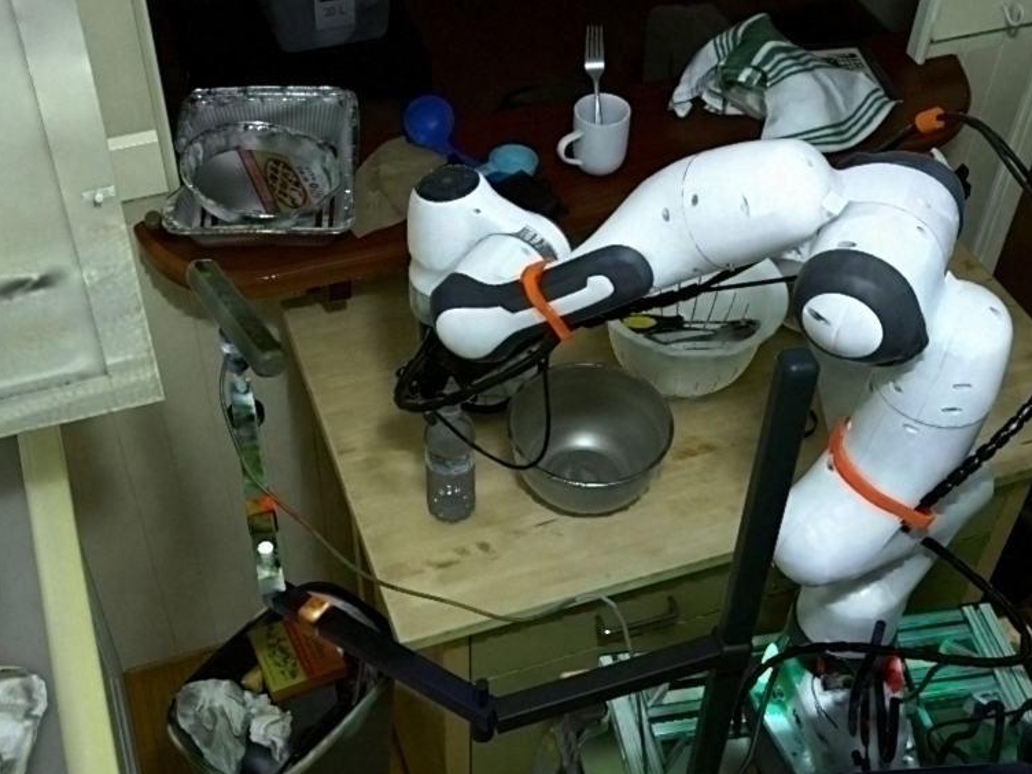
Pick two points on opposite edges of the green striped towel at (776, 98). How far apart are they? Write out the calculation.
Real size ≈ 27.2 cm
Opposite edges: (699, 50), (852, 145)
Size in the image = sqrt((852 - 699)^2 + (145 - 50)^2) = 180 px
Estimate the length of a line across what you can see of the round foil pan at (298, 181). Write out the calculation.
Real size ≈ 22.9 cm
Opposite edges: (181, 174), (341, 174)
Size in the image = 341 - 181 = 160 px
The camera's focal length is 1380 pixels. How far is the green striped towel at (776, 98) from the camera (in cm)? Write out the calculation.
Distance = focal length * real size / size in the image = 1380 * 27.2 / 180 = 208.5 cm
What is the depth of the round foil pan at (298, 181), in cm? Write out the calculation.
Distance = focal length * real size / size in the image = 1380 * 22.9 / 160 = 197.5 cm
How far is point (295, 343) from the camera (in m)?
2.036
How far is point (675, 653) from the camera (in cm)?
116.5
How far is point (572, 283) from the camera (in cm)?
128.4
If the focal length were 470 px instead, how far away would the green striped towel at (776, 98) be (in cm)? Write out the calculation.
Distance = focal length * real size / size in the image = 470 * 27.2 / 180 = 71.0 cm
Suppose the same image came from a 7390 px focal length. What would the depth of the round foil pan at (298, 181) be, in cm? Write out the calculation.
Distance = focal length * real size / size in the image = 7390 * 22.9 / 160 = 1057.7 cm
